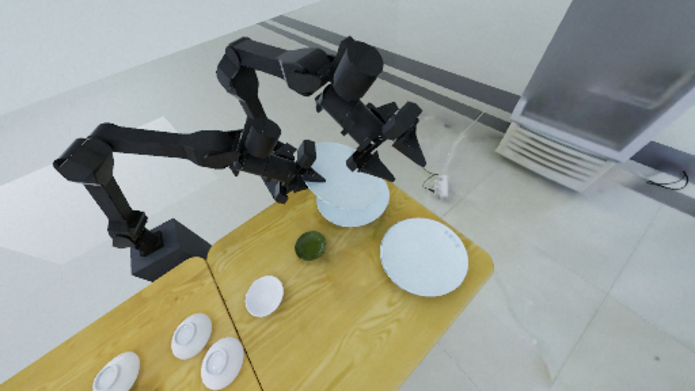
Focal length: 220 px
Prompt: From the camera's point of view, how much farther is the upright green bowl at (x=315, y=247) than the point at (x=352, y=78)?
Response: 323mm farther.

Prompt: Need to know the nearer one: the point at (x=430, y=236) or the point at (x=277, y=65).
Response: The point at (x=277, y=65) is nearer the lens.

Prompt: How far is the upright white bowl at (x=258, y=304) from where the picture was taken?
Response: Around 559mm.

